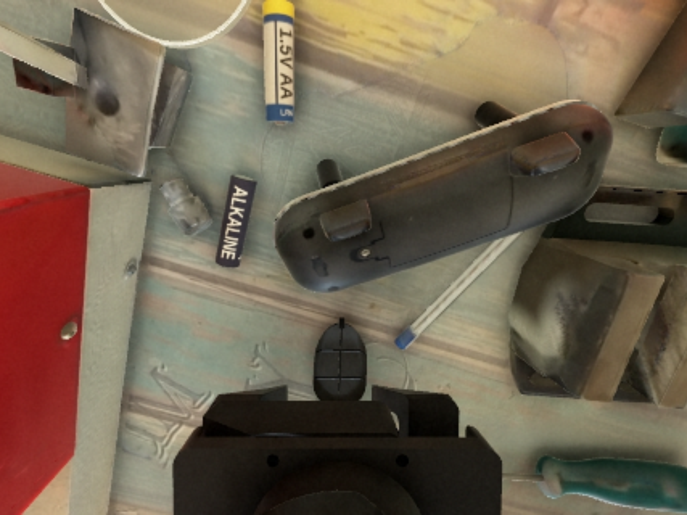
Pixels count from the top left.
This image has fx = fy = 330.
Which of these is closer to the viewer: the surface at (274,496) or the teal screwdriver at pixel (641,483)? Answer: surface at (274,496)
Estimate depth: the black rounded gadget at pixel (488,182). (Unit: m) Digits only. Answer: 0.138
camera to the surface at (337,364) longer than camera to the surface at (417,428)? Yes or no? Answer: Yes
Work out how far the teal screwdriver at pixel (641,483) is from the pen at pixel (488,258). (Unit: m) Digits only. Answer: 0.187
Say the depth of the pen at pixel (488,258). (Unit: m) Digits only. Answer: 0.188
Estimate the distance from the camera to the surface at (658,366). (Unit: m) Digits only. Answer: 0.169
I'd like the distance from the camera to the surface at (530,255). (Unit: m) Digits only. Answer: 0.196
